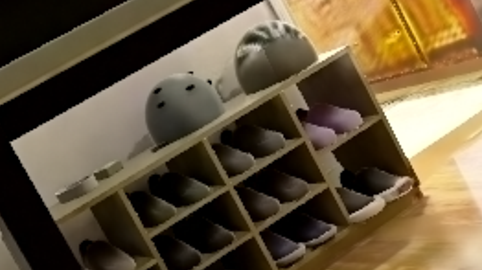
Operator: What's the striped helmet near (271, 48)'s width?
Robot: Approx. 0.22 meters
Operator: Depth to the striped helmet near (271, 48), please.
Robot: Approx. 2.42 meters
